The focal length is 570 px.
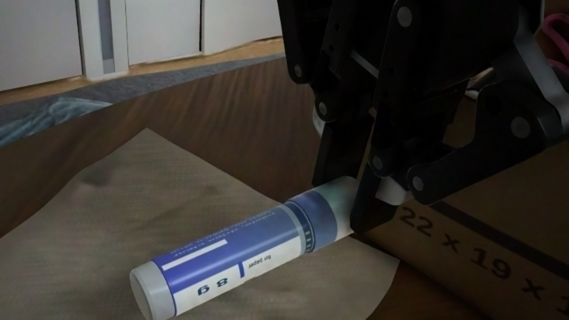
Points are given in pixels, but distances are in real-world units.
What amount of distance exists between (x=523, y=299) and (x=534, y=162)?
0.07 meters

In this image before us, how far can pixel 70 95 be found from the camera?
1.35 metres

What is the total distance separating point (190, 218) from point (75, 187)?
0.07m

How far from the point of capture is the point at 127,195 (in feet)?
1.08

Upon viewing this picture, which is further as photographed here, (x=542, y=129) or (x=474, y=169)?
(x=474, y=169)

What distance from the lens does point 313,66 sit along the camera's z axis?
0.23 metres

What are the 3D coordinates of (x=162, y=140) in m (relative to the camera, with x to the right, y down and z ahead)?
(-0.082, -0.013, 0.386)

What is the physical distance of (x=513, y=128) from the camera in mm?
154

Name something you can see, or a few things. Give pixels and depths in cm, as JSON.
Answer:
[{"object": "glue stick", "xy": [209, 275], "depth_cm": 20.8}, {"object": "scissors", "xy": [555, 36], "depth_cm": 41.0}]

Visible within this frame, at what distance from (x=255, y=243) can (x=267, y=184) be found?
136 mm

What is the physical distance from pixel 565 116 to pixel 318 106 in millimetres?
98

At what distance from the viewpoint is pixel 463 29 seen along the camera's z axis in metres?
0.16

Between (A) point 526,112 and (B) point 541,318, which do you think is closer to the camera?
(A) point 526,112

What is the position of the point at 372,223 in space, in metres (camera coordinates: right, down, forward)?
(0.037, 0.026, 0.239)

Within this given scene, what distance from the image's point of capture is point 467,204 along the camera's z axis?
0.829ft

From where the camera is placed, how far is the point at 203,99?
1.469ft

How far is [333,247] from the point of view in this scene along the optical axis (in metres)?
0.30

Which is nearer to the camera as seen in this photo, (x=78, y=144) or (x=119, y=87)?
(x=78, y=144)
